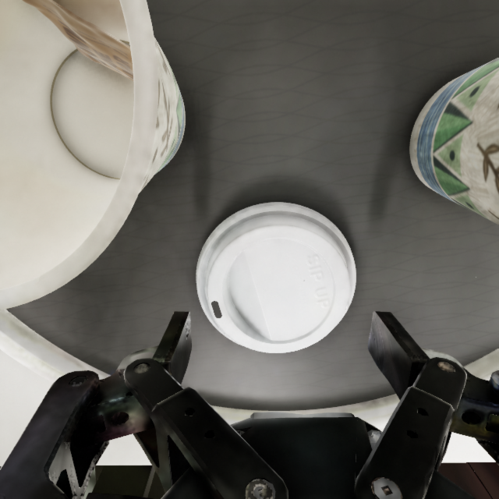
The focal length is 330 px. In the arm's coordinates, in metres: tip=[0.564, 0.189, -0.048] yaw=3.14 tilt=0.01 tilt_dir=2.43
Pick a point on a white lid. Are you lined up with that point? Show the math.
White lid: at (284, 304)
Going straight down, the gripper lands at: (277, 304)
Error right in the image ~ 0.004 m
Error up in the image ~ 0.000 m
Image right, in the arm's axes = (cos(yaw), sin(yaw)) = (cos(3.14), sin(3.14)) = (-1.000, 0.002)
Image up, in the arm's axes = (-sin(yaw), cos(yaw)) = (-0.002, -1.000)
Move = error right * image right + error up * image up = 0.004 * (-1.000, 0.002) + 0.000 * (-0.002, -1.000) = (-0.004, 0.000) m
Target = tip + move = (0.564, 0.189) + (-0.004, 0.000) = (0.560, 0.189) m
Length of the move = sqrt((-0.004)**2 + 0.000**2) = 0.004 m
Lined up (within 0.02 m)? 0.004 < 0.02, so yes
